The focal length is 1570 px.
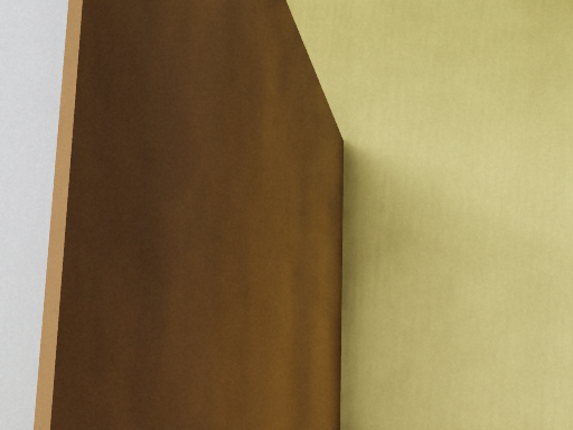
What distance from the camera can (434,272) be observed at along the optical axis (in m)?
0.506

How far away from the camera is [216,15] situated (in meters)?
0.347

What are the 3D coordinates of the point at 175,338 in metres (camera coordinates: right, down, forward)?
(-0.021, 0.024, 0.301)

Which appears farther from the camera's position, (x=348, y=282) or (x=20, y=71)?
(x=348, y=282)

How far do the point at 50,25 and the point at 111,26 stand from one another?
16 mm

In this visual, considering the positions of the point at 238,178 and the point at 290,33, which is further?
the point at 290,33

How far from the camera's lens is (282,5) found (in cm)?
42.7

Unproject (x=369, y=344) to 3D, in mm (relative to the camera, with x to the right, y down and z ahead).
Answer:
(27, 41, 502)

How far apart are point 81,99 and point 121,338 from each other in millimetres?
43

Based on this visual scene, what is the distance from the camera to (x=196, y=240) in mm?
320

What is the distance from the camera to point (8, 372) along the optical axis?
0.235 metres

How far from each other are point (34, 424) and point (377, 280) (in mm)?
287

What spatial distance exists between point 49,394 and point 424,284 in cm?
28.6

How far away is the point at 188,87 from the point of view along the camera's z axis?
31.9cm

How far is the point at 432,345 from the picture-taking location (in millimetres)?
498

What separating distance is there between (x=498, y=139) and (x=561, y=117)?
0.022 meters

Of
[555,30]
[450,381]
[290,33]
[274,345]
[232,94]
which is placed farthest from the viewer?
[555,30]

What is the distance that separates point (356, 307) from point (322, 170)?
52mm

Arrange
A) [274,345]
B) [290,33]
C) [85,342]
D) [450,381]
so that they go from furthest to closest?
[450,381], [290,33], [274,345], [85,342]

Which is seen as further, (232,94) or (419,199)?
(419,199)

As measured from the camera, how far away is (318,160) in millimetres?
475

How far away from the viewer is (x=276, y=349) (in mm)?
399

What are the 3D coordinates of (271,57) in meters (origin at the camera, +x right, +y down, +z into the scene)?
(-0.004, -0.041, 0.408)
